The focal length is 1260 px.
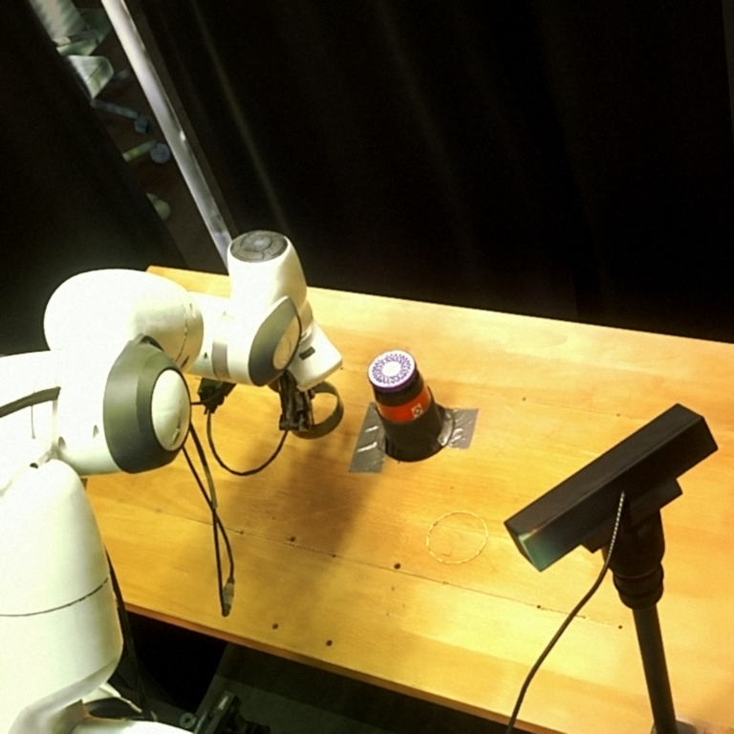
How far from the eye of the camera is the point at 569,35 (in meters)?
1.786

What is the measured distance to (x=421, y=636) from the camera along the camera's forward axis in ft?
5.043

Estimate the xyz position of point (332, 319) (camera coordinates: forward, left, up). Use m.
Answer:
(1.949, 0.054, 0.073)

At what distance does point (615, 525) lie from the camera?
0.999 meters

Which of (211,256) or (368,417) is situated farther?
(211,256)

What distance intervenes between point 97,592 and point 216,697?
63.62 inches

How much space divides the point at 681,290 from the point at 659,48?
484 millimetres

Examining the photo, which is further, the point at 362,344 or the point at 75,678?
the point at 362,344

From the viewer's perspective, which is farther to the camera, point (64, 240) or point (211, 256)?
point (211, 256)

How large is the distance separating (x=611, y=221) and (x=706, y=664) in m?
0.839

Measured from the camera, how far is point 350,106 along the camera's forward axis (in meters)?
2.017

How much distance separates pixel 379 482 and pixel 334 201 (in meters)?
0.712

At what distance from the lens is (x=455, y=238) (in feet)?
7.093

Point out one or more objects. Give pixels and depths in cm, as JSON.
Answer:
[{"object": "dark container", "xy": [403, 399], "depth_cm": 165.3}]

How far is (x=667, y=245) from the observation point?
1997 millimetres

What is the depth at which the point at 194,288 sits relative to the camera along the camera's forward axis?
209.1 cm

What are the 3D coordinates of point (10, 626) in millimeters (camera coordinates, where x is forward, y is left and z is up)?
(1011, 286, -208)

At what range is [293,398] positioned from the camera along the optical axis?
5.283ft
